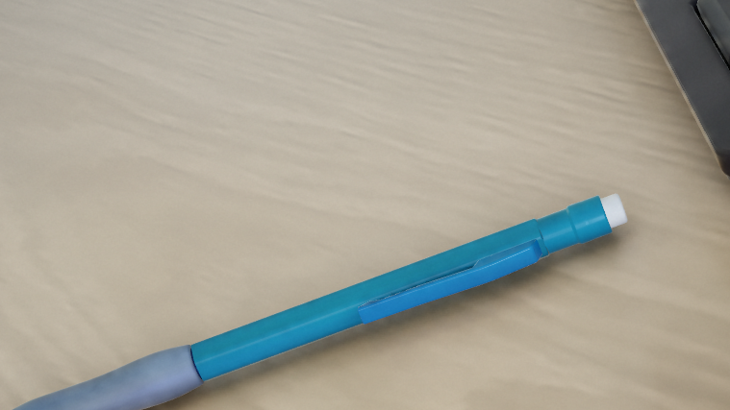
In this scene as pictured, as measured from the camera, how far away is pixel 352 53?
2.100ft

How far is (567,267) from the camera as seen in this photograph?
0.487 meters

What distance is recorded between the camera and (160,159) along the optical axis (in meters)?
0.626

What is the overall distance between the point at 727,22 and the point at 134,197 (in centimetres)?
17.3

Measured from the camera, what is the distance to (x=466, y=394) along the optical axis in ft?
1.501

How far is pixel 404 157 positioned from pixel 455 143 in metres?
0.013

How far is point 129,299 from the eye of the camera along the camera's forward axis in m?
0.557

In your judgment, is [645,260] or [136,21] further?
[136,21]

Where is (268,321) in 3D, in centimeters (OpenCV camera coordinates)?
(-2.0, 2.4, 49.6)

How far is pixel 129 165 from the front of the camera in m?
0.631

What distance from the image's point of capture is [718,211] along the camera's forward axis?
483 millimetres

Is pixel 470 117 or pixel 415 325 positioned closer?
pixel 415 325

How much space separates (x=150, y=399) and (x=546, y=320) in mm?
85

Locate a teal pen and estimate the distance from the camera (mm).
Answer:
(119, 387), 498 mm

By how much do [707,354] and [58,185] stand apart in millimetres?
249

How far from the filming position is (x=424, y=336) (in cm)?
48.5

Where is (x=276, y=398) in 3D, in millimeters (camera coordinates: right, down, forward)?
(-18, 39, 486)
